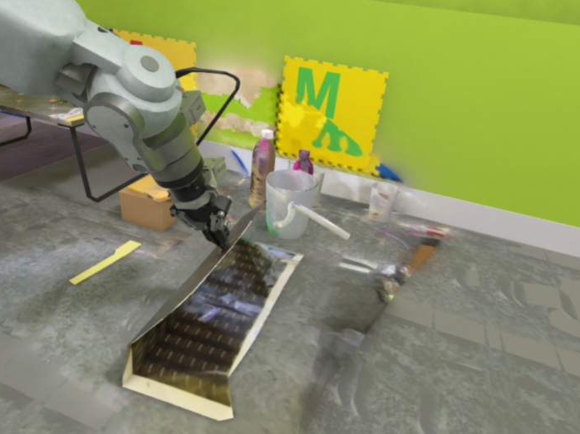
Input: The yellow strip at pixel column 121, row 251 — depth? Give it in meters. Digits only.
Output: 0.829
Input: Are the camera and the carton at pixel column 130, row 202 separated by more than 2 metres?
Output: no
Input: How far back from the lens is the translucent measuring jug at pixel column 285, row 206? Give it in meters. Digits only.
Output: 0.887
Input: Please report the distance between the lens and the translucent beaker at pixel column 382, row 197. Give it in meters. Digits only.
Output: 1.042
Input: Estimate the distance between the camera and the long dark patterned sheet at pixel column 179, row 343. Give it in meters. Digits only.
Output: 0.630
Input: How far is the spot at column 292, row 378 from where the picture was taken? Give it in meters. Digits only.
Output: 0.597
Input: Find the real distance, not the image one, between the carton at pixel column 130, row 202 and the spot at column 90, row 426. Give it in meters. Digits only.
Output: 0.516
